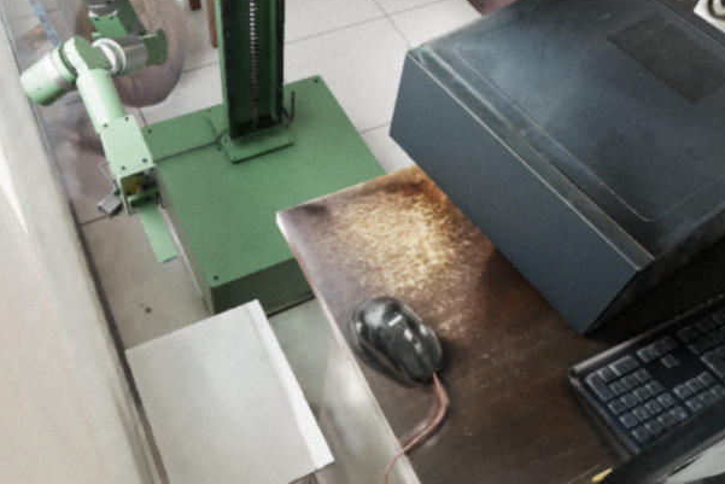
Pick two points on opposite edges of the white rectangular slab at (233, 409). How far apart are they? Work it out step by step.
Physical span ≈ 24.9 cm
Opposite edges: (154, 440), (299, 385)
Span in the image = √((299 - 154)² + (440 - 385)²) = 155 px
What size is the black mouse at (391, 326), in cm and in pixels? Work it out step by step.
Physical span ≈ 12.1 cm
Opposite edges: (366, 301), (435, 371)
Span in the image = √((435 - 366)² + (371 - 301)²) = 98 px
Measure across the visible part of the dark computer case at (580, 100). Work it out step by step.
Physical span ≈ 43.0 cm
Opposite edges: (494, 10), (715, 241)
Span in the image = √((715 - 494)² + (241 - 10)²) = 320 px
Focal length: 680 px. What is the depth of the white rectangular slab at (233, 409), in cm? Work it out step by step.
Distance = focal length × physical span / span in the image = 680 × 24.9 / 155 = 109.2 cm
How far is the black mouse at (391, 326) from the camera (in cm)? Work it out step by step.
Distance = focal length × physical span / span in the image = 680 × 12.1 / 98 = 84.0 cm
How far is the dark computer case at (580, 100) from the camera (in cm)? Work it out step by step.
Distance = focal length × physical span / span in the image = 680 × 43.0 / 320 = 91.4 cm
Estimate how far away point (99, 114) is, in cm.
85.4
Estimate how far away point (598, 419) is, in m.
0.823
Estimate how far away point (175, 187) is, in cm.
163.2
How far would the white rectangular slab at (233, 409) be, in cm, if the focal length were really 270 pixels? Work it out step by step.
Distance = focal length × physical span / span in the image = 270 × 24.9 / 155 = 43.4 cm
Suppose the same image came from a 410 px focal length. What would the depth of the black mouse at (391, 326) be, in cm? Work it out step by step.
Distance = focal length × physical span / span in the image = 410 × 12.1 / 98 = 50.6 cm
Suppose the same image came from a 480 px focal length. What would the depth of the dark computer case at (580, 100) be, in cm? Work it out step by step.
Distance = focal length × physical span / span in the image = 480 × 43.0 / 320 = 64.5 cm
